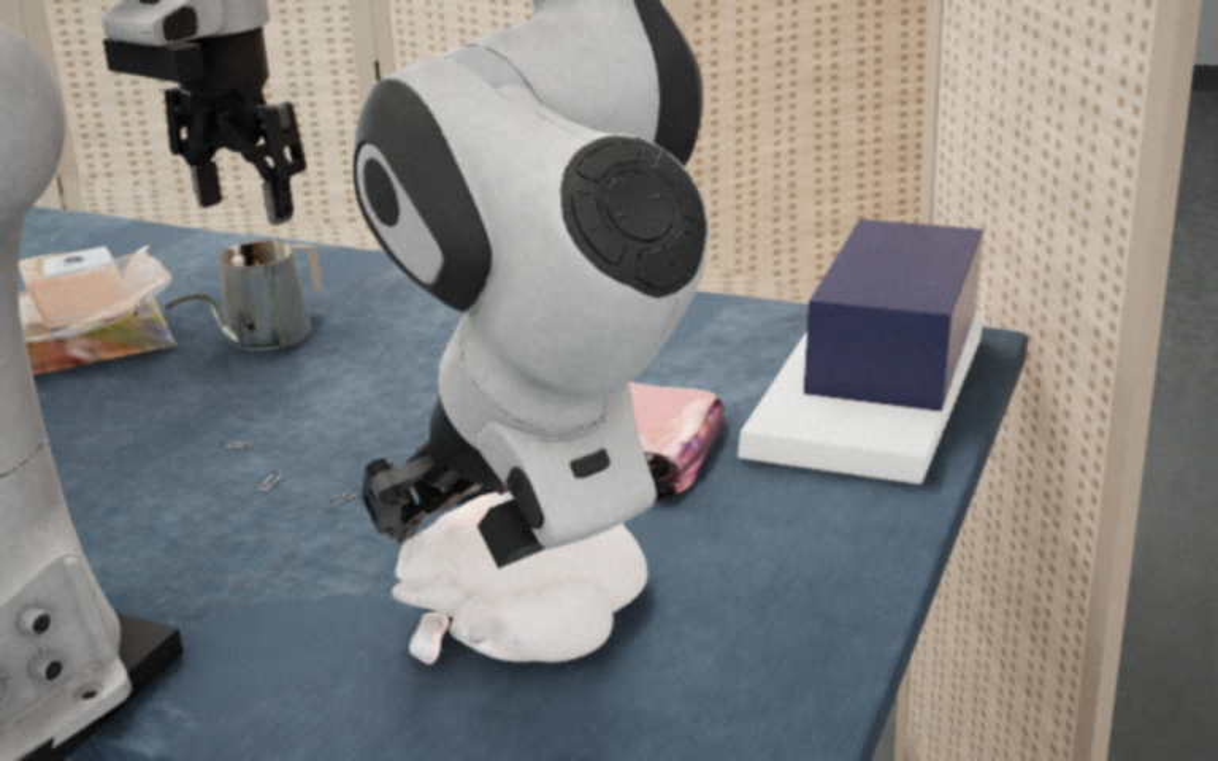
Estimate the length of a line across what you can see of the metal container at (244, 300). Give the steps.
True size: about 10.1 cm
Endpoints: (244, 242), (244, 350)
Size in pixels = 350 - 242 = 108 px
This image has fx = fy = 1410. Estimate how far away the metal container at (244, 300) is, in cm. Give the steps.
Distance from the camera = focal length * true size / size in pixels = 1410 * 10.1 / 108 = 131.9 cm
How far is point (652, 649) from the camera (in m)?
0.835
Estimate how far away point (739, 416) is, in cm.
110.1
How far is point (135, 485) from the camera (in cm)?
103.7
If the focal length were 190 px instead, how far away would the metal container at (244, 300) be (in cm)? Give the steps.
Distance from the camera = focal length * true size / size in pixels = 190 * 10.1 / 108 = 17.8 cm
